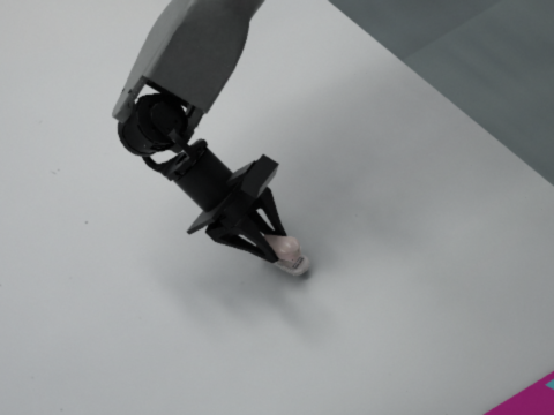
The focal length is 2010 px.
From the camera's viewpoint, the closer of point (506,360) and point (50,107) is point (506,360).
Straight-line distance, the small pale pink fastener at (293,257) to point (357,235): 0.1 metres.
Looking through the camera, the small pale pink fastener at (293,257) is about 2.4 metres away.
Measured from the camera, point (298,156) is 2.5 metres away.
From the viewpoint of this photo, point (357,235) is 2.4 metres away.
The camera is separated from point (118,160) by 2.6 metres.
